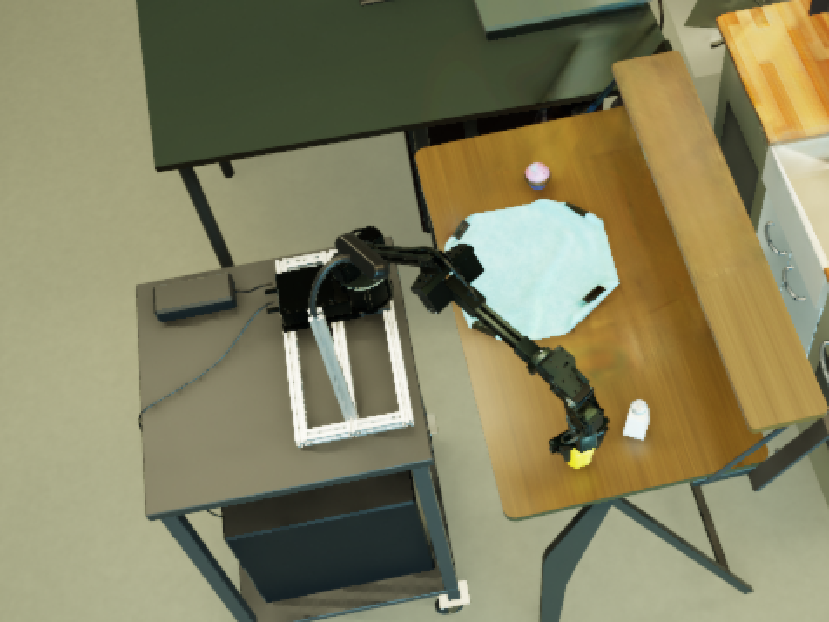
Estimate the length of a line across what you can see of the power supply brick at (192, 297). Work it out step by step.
Real span ~ 14.0 cm
Opposite edges: (153, 305), (233, 290)
Span in pixels = sqrt((233 - 153)**2 + (305 - 290)**2) = 81 px
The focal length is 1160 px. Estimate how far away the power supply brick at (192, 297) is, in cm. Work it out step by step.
Depth = focal length * real span / span in pixels = 1160 * 14.0 / 81 = 200.5 cm
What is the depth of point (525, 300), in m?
2.035
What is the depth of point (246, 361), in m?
1.988
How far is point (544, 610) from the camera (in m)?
2.266
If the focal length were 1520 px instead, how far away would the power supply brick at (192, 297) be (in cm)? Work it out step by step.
Depth = focal length * real span / span in pixels = 1520 * 14.0 / 81 = 262.7 cm
